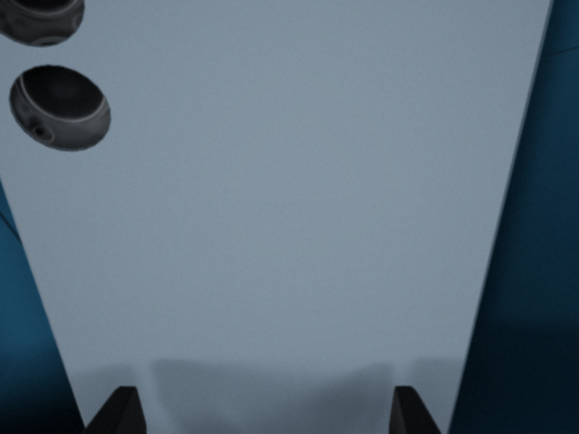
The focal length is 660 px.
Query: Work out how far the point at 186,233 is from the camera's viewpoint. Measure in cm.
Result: That's 10.3 cm.
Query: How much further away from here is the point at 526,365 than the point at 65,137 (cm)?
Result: Something like 4.8 cm.
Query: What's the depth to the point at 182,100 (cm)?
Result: 8.8 cm.
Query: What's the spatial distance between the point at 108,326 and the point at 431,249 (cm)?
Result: About 5.7 cm, straight-line.
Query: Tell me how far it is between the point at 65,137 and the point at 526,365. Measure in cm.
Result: Somewhere around 11.1 cm.
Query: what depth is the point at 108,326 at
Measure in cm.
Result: Depth: 11.7 cm.
